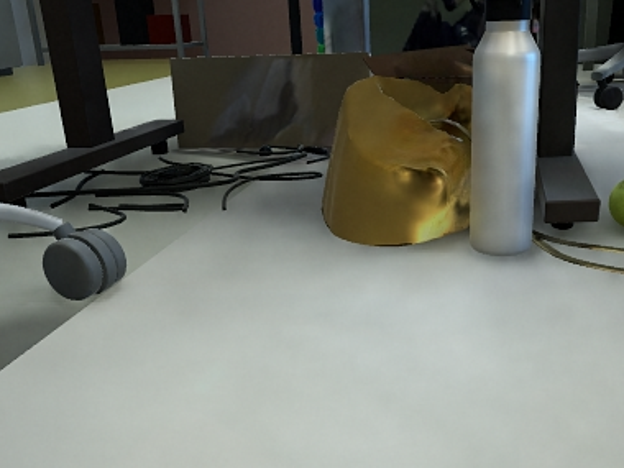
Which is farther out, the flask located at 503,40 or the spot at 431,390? flask located at 503,40
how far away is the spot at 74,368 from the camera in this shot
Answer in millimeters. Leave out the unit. 572
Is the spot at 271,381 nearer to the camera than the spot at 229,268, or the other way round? spot at 271,381
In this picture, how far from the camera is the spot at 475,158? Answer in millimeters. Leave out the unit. 735
